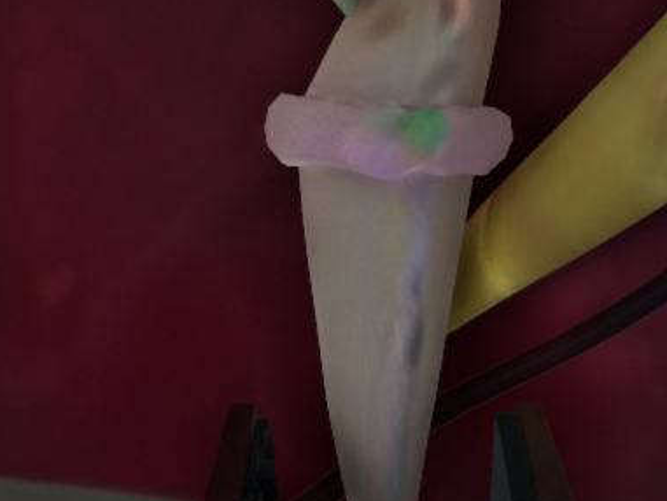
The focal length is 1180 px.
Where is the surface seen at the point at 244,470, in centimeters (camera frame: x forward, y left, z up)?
(16.3, 1.2, -3.0)

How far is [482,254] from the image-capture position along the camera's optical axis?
0.180m

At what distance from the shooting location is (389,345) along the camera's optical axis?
0.171m

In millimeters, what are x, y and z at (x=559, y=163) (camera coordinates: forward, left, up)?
(174, -34, 13)

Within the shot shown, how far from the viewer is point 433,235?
16.7 centimetres

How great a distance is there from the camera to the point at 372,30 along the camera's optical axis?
0.534 ft

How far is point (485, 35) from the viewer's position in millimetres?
163

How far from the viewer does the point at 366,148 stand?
15.7cm

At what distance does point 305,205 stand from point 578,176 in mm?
41

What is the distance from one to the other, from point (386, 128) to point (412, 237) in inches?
0.70

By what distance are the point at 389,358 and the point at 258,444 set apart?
0.074 ft

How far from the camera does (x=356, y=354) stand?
17.3 centimetres

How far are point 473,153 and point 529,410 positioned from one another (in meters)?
0.041

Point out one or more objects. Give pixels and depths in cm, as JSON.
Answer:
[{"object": "long cream cone", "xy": [386, 237], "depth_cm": 16.6}]

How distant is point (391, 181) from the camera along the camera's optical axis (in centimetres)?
16.3
